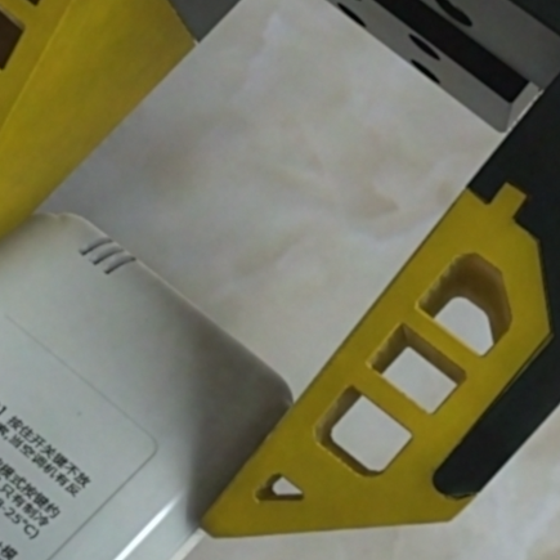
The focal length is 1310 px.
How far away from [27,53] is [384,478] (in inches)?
2.88

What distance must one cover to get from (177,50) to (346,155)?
0.382 ft

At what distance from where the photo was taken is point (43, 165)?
0.199 m

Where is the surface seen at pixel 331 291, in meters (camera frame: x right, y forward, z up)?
(0.012, 0.304, -0.003)

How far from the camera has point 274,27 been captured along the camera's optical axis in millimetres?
344

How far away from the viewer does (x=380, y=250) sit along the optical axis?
0.315 meters

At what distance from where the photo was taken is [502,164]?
0.511 feet

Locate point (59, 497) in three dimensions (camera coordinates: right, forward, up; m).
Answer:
(-0.029, 0.175, -0.029)

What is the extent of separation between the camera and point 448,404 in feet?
0.539

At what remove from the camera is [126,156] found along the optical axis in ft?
1.000

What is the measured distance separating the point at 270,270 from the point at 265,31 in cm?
7.5

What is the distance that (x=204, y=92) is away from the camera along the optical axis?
323 millimetres

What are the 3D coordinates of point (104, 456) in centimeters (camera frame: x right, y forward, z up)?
(-2.4, 18.0, -2.4)

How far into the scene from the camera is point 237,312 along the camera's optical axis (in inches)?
11.49

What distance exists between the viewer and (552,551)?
0.286 meters
